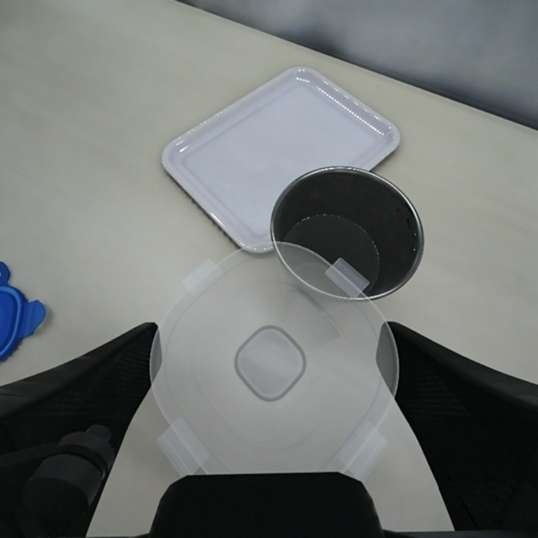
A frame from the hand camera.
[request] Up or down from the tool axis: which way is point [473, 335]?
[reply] down
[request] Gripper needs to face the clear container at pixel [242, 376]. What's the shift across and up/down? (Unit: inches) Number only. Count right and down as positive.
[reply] (-0.9, +3.9)
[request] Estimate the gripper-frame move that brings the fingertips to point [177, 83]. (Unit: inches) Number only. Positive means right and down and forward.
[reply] (-5.1, -8.0, +13.4)
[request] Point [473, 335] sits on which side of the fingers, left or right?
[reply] right
